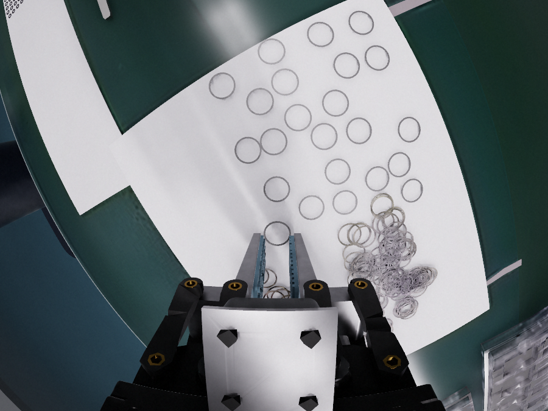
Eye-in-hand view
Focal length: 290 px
If the gripper moves 4 centimetres in the direction it points, is it still short of the white paper sheet at (186, 179), or not? (yes/no) -> No
If the gripper moves 1.2 centimetres in the direction it points, is it still short of the flat narrow strip at (394, 11), or not? (yes/no) -> Yes
Is the white paper sheet at (186, 179) further left than the gripper is? (yes/no) -> Yes
